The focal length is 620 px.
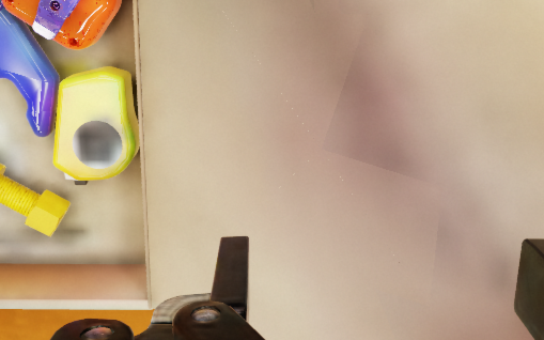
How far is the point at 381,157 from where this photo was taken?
0.884 feet

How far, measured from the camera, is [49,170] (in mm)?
414

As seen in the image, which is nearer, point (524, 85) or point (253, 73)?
point (524, 85)

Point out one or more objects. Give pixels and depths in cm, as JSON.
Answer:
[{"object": "yellow tape measure", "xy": [94, 153], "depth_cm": 38.4}, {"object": "yellow toy nut", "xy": [53, 212], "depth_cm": 39.8}]

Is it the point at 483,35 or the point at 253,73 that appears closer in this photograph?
the point at 483,35

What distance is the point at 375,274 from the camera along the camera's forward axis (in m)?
0.285

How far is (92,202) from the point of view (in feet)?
1.384

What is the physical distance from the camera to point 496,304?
25.3 cm

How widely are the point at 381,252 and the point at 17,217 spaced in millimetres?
265

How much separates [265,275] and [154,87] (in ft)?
0.393

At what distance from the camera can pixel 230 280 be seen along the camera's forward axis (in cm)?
13.0

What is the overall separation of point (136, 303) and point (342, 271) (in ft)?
0.510

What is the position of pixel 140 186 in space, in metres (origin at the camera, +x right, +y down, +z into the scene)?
(-0.089, 0.011, 0.419)

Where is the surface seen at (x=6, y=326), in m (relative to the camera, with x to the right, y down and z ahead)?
(-0.196, 0.116, 0.460)

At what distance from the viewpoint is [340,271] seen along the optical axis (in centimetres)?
29.6

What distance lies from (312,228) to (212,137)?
0.073 meters

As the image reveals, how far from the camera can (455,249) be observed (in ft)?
0.848

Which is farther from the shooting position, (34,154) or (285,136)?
(34,154)
